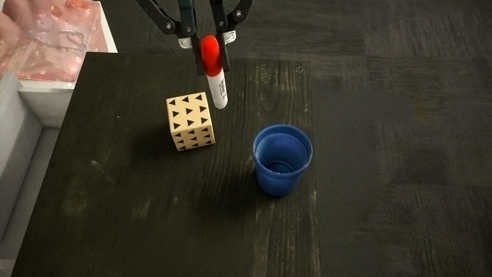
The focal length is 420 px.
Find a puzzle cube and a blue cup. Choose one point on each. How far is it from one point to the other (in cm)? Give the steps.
Puzzle cube: pixel (193, 114), depth ≈ 58.4 cm
Blue cup: pixel (284, 164), depth ≈ 60.7 cm
Difference across the image ≈ 14.8 cm
Depth difference = 60.7 - 58.4 = 2.3 cm
Straight-line distance = √(difference across the image² + depth difference²) = √(14.8² + 2.3²) = 15.0 cm
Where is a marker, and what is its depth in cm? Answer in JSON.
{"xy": [222, 97], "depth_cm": 48.7}
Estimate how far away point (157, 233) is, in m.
0.552
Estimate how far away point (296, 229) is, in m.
0.557
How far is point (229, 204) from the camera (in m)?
0.575
